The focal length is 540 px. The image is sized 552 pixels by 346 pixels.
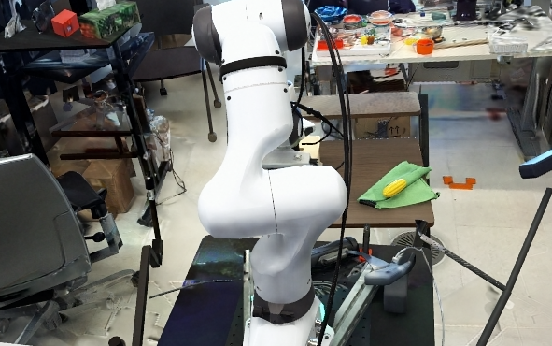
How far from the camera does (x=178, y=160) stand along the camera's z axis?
320.2 cm

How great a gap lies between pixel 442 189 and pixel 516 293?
71.4 centimetres

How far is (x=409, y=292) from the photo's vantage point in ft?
4.120

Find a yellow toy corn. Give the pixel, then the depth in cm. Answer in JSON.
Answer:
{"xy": [400, 184], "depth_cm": 159.6}

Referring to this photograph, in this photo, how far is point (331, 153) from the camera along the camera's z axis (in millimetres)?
1836

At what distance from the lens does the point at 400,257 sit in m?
1.222

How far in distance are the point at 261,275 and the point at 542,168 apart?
59.6 centimetres

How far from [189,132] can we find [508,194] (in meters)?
1.905

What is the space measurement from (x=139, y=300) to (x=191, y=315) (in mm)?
137

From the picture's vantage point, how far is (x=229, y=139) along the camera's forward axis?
914 mm

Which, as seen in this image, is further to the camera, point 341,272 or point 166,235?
point 166,235

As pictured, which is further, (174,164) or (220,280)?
(174,164)

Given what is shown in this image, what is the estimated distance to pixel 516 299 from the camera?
2.137 meters

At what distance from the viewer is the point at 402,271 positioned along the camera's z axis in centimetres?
119.9

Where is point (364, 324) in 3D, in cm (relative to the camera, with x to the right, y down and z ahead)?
(19.3, 33.0, 118.1)

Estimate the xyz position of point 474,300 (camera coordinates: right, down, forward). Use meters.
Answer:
(0.783, 0.504, 2.152)

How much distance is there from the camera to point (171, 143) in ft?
11.055

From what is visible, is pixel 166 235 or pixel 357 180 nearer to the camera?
pixel 357 180
